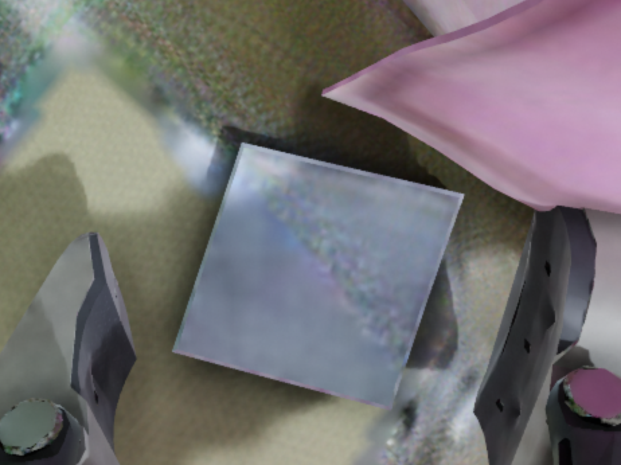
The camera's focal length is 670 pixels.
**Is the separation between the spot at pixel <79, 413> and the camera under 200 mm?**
yes

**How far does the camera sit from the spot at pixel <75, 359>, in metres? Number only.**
0.098

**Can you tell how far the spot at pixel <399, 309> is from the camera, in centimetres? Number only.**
14.3

